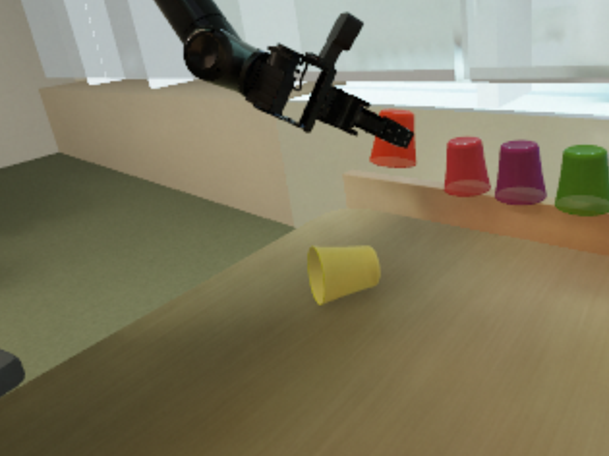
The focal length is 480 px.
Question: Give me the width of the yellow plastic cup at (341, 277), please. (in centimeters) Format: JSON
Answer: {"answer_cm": 6}

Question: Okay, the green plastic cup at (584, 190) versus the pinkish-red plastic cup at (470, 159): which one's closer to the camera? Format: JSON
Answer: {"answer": "green plastic cup"}

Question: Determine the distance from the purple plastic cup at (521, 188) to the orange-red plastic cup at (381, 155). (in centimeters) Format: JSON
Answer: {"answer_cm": 21}

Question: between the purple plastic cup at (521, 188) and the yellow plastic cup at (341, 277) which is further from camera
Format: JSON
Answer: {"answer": "purple plastic cup"}

